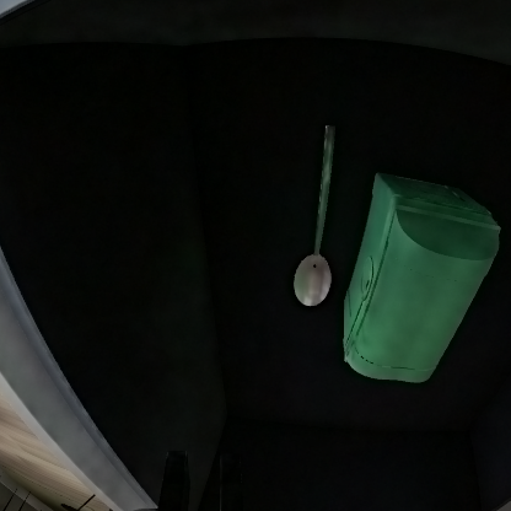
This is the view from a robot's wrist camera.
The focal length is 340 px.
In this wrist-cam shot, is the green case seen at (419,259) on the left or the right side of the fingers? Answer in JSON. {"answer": "right"}
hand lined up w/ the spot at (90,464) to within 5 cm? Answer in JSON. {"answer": false}
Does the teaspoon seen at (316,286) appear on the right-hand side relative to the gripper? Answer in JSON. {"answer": true}
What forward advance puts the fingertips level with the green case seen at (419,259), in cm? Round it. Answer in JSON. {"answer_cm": 7}
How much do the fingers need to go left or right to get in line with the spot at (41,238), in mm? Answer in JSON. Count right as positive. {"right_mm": -62}
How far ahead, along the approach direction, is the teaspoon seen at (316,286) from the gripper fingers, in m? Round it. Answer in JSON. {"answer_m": 0.20}
